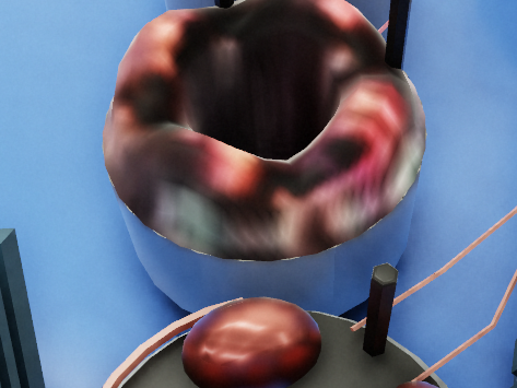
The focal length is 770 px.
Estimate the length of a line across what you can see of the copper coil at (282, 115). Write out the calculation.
Real span ≈ 3.3 cm
Endpoints: (109, 106), (425, 124)
Span in the image = √((425 - 109)² + (124 - 106)²) = 317 px
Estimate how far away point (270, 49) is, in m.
0.087
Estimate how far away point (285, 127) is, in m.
0.097
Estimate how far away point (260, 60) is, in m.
0.088
